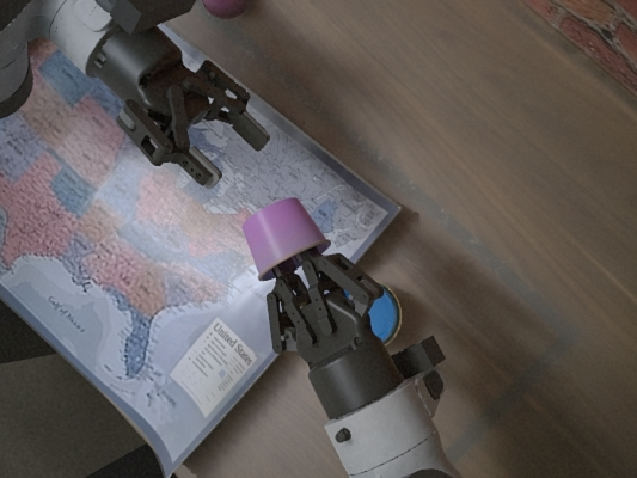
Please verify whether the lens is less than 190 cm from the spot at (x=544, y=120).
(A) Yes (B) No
(A)
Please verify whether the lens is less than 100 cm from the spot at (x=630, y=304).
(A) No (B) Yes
(B)
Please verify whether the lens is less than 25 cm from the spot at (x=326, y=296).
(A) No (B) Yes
(A)
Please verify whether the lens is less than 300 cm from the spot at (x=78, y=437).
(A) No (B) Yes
(B)
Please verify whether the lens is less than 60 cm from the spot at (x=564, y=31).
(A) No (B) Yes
(A)
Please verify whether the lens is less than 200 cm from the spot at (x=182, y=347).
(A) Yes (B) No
(A)
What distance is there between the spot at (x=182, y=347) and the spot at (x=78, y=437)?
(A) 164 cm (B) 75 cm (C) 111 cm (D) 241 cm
(C)
